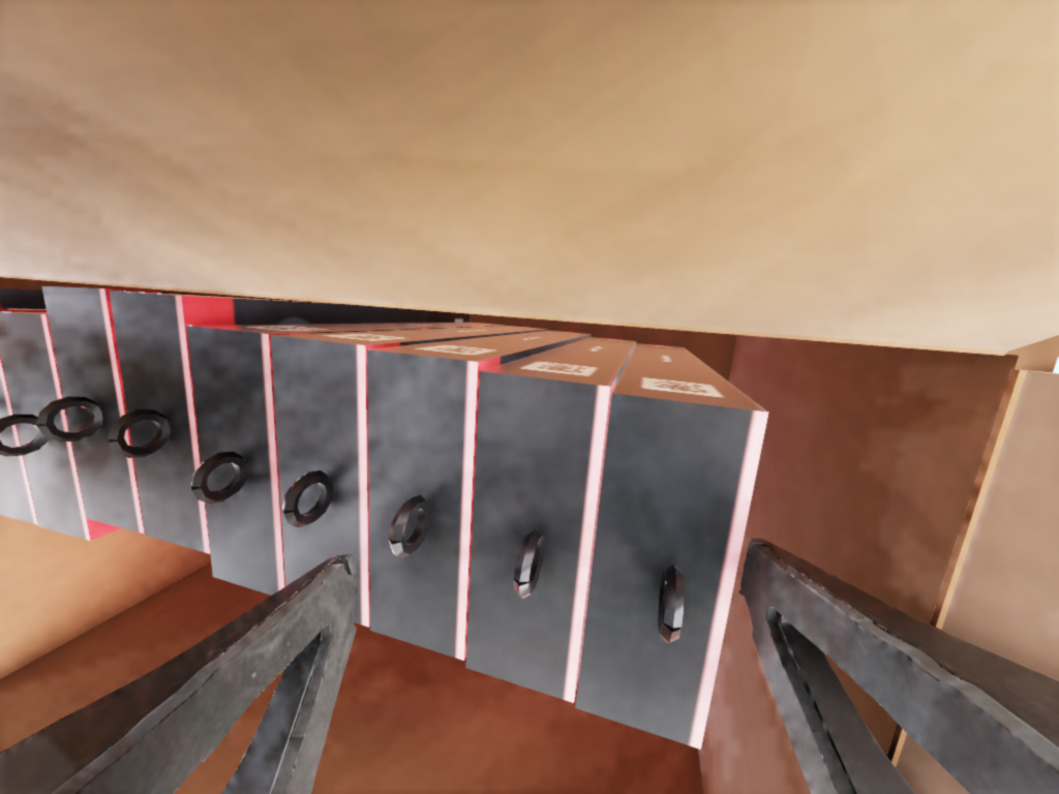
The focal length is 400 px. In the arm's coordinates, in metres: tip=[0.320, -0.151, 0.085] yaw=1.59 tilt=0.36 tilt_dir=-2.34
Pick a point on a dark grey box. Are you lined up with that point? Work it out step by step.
Dark grey box: at (313, 512)
Spot straight below the gripper: (611, 409)
Offset right in the picture ≈ -0.056 m
Offset up in the picture ≈ 0.014 m (measured parallel to the ground, though from here the point appears below the landing spot)
Picture right, in the arm's axes = (cos(yaw), sin(yaw)) = (cos(1.59), sin(1.59)) = (-0.019, 1.000)
Picture up, in the arm's axes = (-sin(yaw), cos(yaw)) = (-1.000, -0.019)
Move = offset right × picture right + offset up × picture up = -0.056 × (-0.019, 1.000) + 0.014 × (-1.000, -0.019) = (-0.013, -0.056) m
Target = tip + move = (0.320, -0.151) + (-0.013, -0.056) = (0.307, -0.207) m
Distance to move = √((-0.013)² + (-0.056)²) = 0.057 m
Lined up (within 0.02 m)? 0.057 ≥ 0.02, so no
